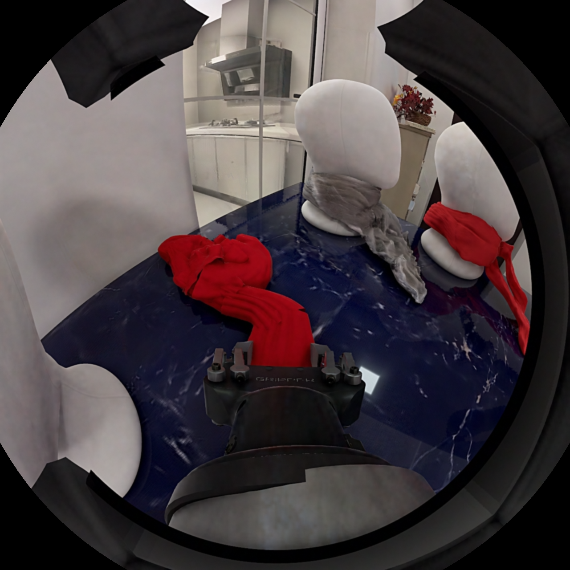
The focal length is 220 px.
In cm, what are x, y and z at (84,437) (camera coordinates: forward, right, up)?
(9.7, -16.0, -12.2)

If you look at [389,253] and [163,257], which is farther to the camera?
[389,253]

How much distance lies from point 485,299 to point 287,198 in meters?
0.487

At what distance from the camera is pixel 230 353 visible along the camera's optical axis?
0.226m

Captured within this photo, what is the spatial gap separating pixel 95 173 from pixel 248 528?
1.226 feet

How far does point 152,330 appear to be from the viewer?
23.7cm

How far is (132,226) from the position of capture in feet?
0.987

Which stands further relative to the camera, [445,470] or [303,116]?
[303,116]

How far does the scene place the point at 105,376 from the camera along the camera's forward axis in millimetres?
164

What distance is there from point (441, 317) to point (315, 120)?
357mm

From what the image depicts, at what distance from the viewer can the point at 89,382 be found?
0.462 feet

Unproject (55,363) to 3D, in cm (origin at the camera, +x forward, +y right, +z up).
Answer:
(11.0, -19.4, -6.6)

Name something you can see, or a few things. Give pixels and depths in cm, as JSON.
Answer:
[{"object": "bright red scarf", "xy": [237, 272], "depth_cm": 27.2}, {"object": "grey scarf", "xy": [344, 207], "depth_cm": 35.7}]

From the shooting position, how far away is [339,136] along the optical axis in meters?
0.286

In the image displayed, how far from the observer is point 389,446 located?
157 millimetres

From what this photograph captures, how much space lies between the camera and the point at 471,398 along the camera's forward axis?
181mm

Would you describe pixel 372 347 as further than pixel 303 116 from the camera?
No

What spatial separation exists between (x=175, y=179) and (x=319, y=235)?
278mm
